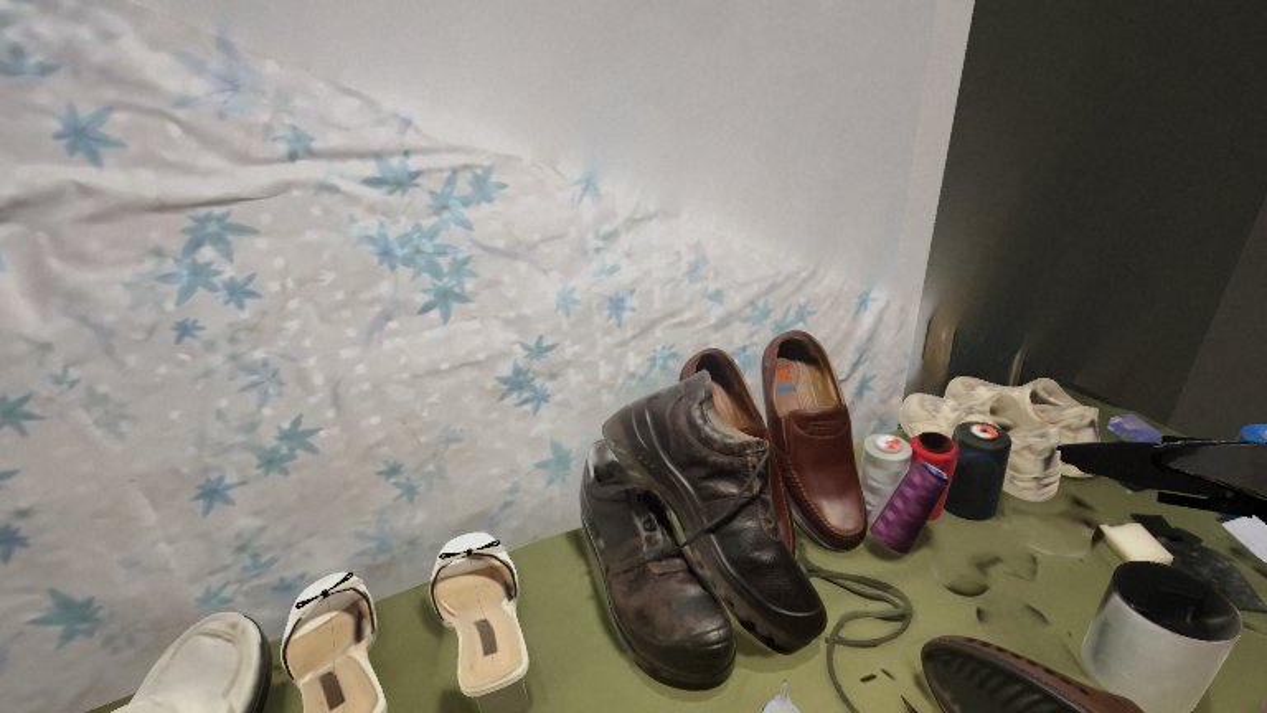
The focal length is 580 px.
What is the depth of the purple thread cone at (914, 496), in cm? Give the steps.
True size: about 10.3 cm
Edges: (886, 546), (932, 467)
Apparent size = sqrt((932 - 886)^2 + (546 - 467)^2) = 91 px
Distance = focal length * true size / apparent size = 580 * 10.3 / 91 = 65.6 cm
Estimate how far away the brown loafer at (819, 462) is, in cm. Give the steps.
True size: about 29.5 cm
Edges: (783, 333), (845, 552)
Apparent size = sqrt((845 - 783)^2 + (552 - 333)^2) = 228 px
Distance = focal length * true size / apparent size = 580 * 29.5 / 228 = 75.0 cm
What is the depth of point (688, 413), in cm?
58.3
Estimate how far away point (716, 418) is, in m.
0.63
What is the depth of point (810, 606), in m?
0.55
